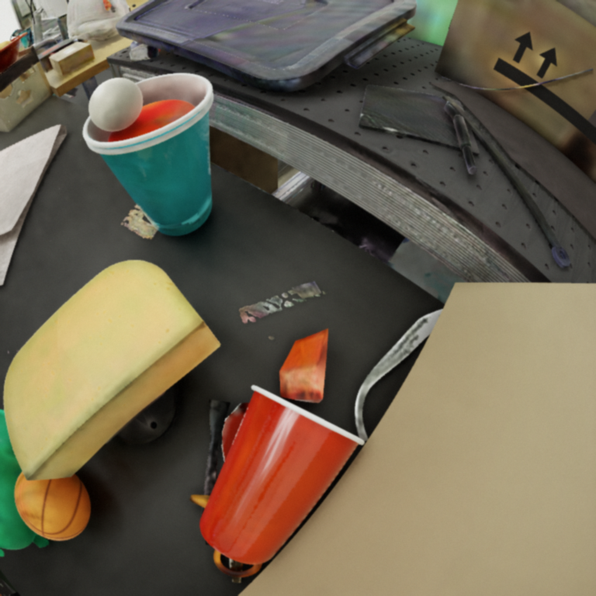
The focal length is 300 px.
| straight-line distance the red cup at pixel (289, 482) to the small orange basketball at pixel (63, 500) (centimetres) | 15 |
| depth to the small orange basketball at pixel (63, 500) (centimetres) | 12 |
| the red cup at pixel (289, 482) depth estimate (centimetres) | 13 |
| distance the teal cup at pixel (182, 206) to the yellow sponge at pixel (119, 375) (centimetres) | 14 |
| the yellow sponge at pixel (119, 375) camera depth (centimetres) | 13 |
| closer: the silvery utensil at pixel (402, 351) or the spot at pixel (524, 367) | spot at pixel (524, 367) |
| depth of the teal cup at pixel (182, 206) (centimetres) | 22 |
